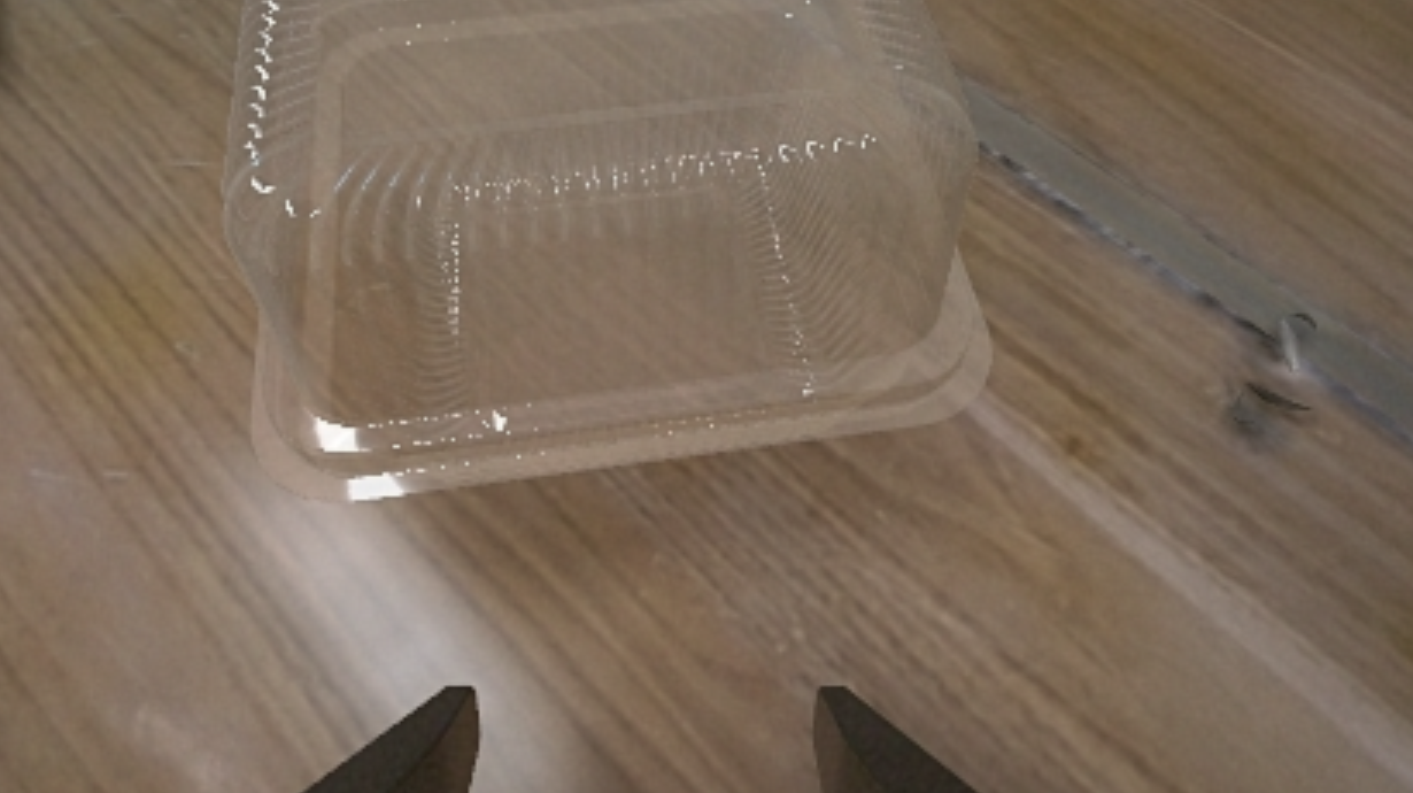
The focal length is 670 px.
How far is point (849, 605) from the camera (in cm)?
15.0
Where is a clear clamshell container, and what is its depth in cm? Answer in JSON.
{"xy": [418, 136], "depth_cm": 8.6}
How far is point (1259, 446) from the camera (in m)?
0.165
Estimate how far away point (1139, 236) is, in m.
0.188
